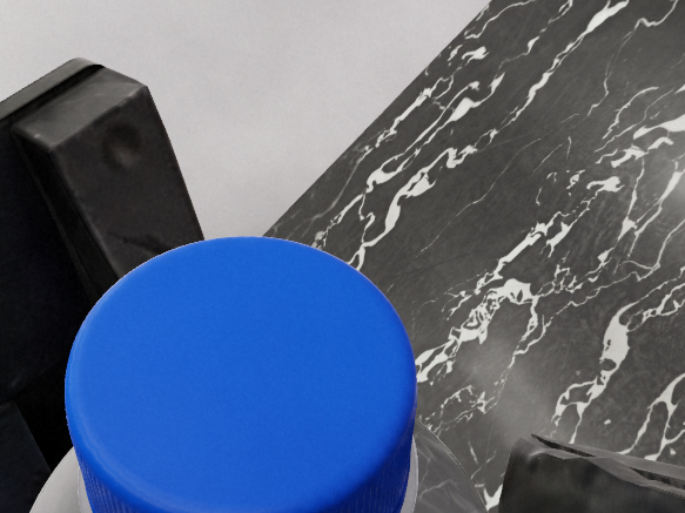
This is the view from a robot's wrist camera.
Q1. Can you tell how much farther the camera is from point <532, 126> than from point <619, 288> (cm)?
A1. 11 cm.

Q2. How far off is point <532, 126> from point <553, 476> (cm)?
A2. 59 cm.

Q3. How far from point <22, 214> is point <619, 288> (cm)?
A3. 43 cm.

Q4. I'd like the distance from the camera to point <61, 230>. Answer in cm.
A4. 18 cm.

